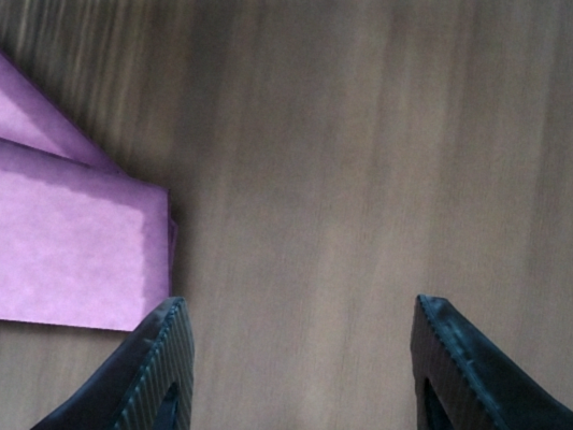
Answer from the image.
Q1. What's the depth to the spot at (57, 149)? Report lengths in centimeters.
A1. 14.5 centimetres

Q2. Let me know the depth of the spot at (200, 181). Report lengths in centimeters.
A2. 16.2 centimetres

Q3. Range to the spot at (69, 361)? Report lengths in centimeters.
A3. 15.0 centimetres

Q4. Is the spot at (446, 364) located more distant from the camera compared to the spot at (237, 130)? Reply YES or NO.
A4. NO

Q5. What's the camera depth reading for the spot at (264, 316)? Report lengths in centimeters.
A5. 16.8 centimetres

